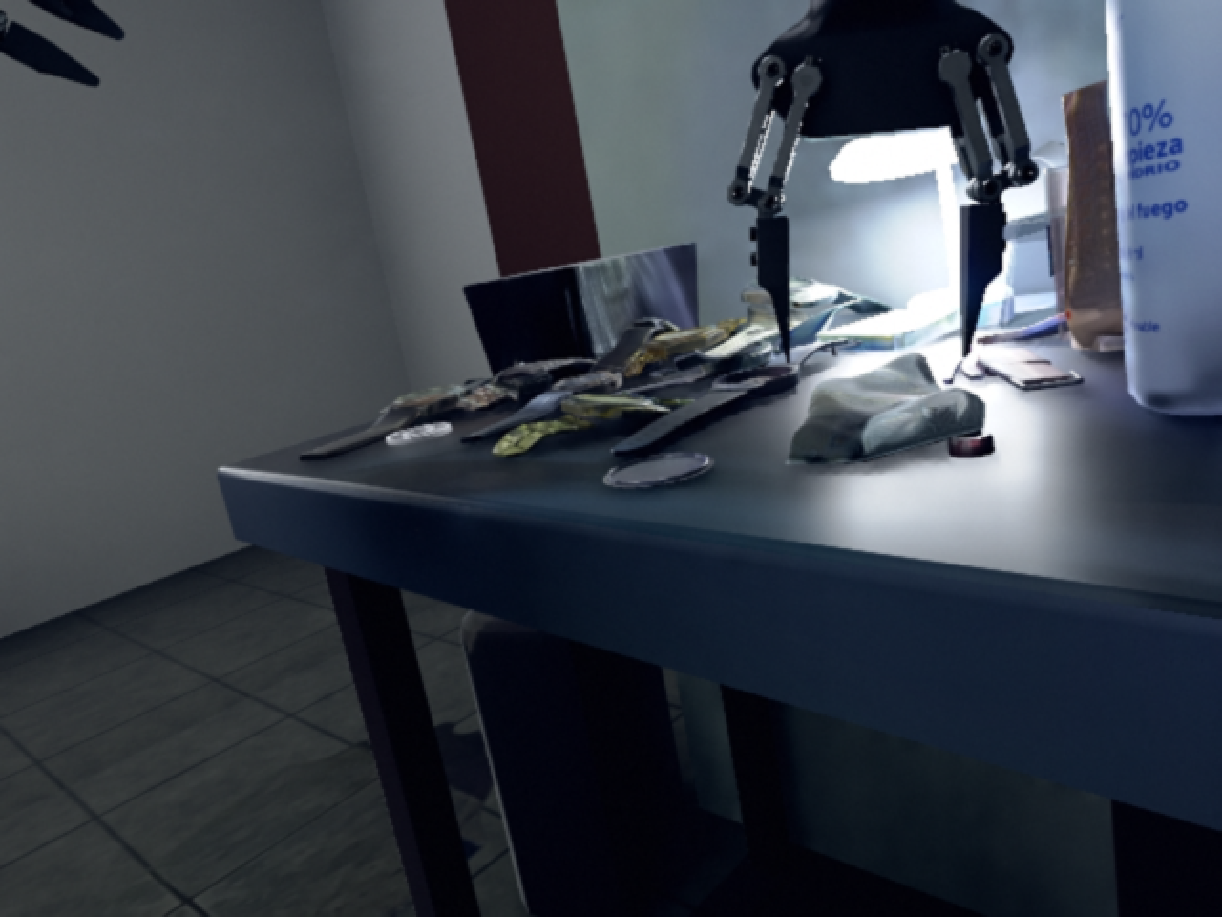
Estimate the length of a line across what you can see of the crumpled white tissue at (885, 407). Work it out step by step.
Real span ~ 6.0 cm
Edge pixels: (794, 433), (961, 387)
Span in pixels = sqrt((961 - 794)**2 + (433 - 387)**2) = 173 px
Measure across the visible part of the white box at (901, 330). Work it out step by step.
Real span ~ 7.5 cm
Edge pixels: (832, 330), (954, 330)
Span in pixels = 954 - 832 = 122 px
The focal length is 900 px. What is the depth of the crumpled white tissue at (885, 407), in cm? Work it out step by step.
Distance = focal length * real span / span in pixels = 900 * 6.0 / 173 = 31.2 cm
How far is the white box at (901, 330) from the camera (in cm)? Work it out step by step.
Distance = focal length * real span / span in pixels = 900 * 7.5 / 122 = 55.3 cm
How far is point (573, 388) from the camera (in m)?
0.564
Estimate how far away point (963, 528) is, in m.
0.244
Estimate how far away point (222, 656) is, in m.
1.899
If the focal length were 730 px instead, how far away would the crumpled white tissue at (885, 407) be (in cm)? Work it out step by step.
Distance = focal length * real span / span in pixels = 730 * 6.0 / 173 = 25.3 cm
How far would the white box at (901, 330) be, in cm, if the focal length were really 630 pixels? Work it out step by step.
Distance = focal length * real span / span in pixels = 630 * 7.5 / 122 = 38.7 cm
